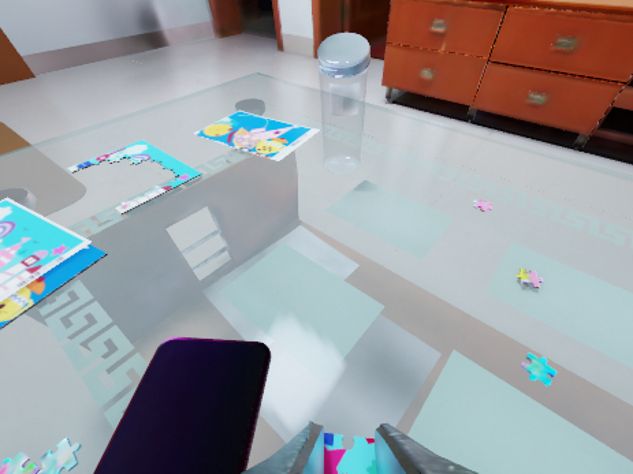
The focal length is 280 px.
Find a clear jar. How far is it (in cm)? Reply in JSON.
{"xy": [350, 101], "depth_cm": 29.0}
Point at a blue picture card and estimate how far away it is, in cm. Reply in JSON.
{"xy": [275, 140], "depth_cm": 42.0}
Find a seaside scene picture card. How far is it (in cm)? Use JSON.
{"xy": [0, 264], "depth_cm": 25.6}
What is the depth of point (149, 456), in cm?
15.4
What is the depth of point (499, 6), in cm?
110.4
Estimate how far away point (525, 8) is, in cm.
106.4
